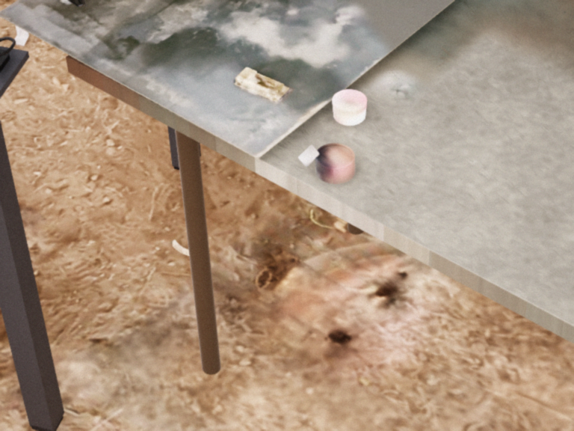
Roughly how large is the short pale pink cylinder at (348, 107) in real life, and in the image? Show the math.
Real size ~ 5.1 cm
Opposite edges: (332, 107), (366, 107)
Size in pixels = 366 - 332 = 34 px
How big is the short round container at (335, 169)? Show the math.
Real size ~ 7.7 cm
Opposite edges: (302, 163), (355, 163)
Size in pixels = 355 - 302 = 53 px
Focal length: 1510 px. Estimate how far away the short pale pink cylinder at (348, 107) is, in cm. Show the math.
Distance = focal length * real size / size in pixels = 1510 * 5.1 / 34 = 226.5 cm
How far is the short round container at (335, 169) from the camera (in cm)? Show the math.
Distance = focal length * real size / size in pixels = 1510 * 7.7 / 53 = 219.4 cm
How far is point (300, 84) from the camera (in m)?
2.356
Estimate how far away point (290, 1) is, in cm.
251.1
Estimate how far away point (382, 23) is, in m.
2.460
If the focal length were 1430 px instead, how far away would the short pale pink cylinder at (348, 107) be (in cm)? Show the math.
Distance = focal length * real size / size in pixels = 1430 * 5.1 / 34 = 214.5 cm
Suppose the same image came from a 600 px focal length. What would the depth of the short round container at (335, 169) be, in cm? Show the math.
Distance = focal length * real size / size in pixels = 600 * 7.7 / 53 = 87.2 cm
